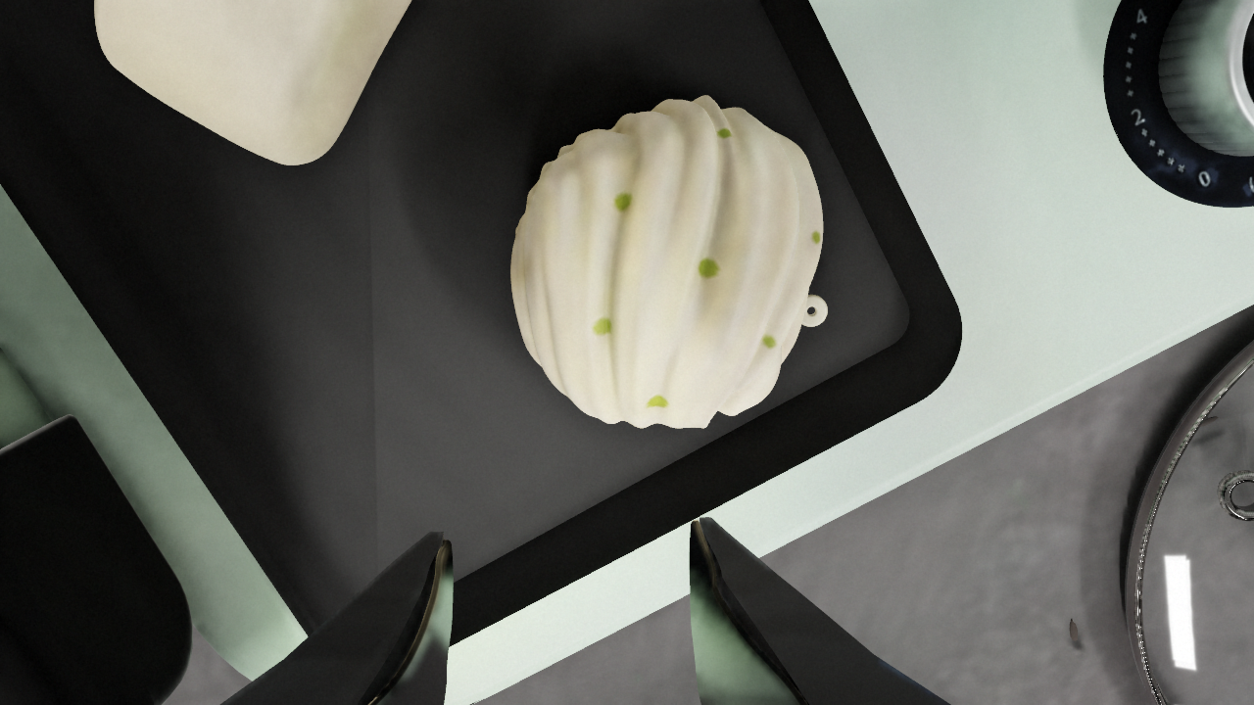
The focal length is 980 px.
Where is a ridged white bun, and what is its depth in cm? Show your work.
Position in the image: (666, 305)
Edge pixels: (659, 103), (676, 427)
Size in pixels = √((676 - 659)² + (427 - 103)²) = 324 px
Real size ≈ 5.4 cm
Depth = focal length · real size / size in pixels = 980 · 5.4 / 324 = 16.3 cm
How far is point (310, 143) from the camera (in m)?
0.16
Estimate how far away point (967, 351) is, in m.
0.18
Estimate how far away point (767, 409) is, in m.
0.20
